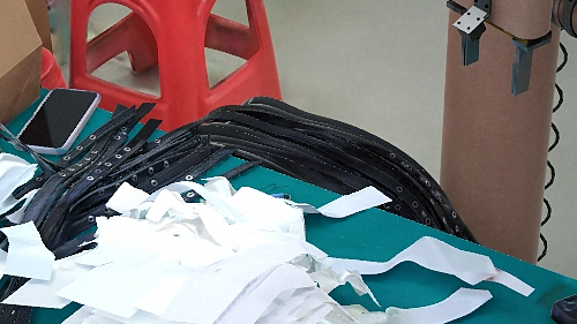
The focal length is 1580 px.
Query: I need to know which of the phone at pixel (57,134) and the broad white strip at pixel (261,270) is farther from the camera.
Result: The phone is farther.
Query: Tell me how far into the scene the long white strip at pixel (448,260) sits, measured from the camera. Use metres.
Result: Somewhere near 2.02 m.
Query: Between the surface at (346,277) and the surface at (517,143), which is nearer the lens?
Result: Going with the surface at (346,277).
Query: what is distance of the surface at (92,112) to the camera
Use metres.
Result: Close to 2.39 m.
